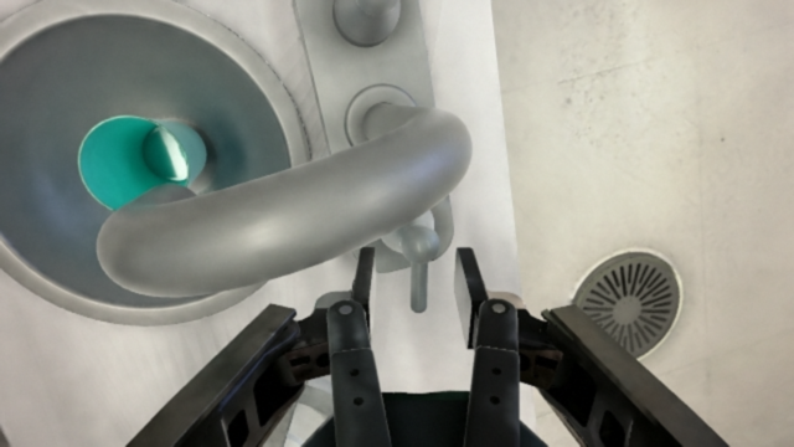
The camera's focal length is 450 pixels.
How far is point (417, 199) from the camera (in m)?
0.089
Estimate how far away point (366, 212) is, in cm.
8.2
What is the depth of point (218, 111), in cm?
27.3
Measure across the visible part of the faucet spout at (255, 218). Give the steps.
Real size ~ 8.0 cm
Edge pixels: (106, 273), (471, 139)
Size in pixels = sqrt((471 - 106)**2 + (273 - 139)**2) = 389 px
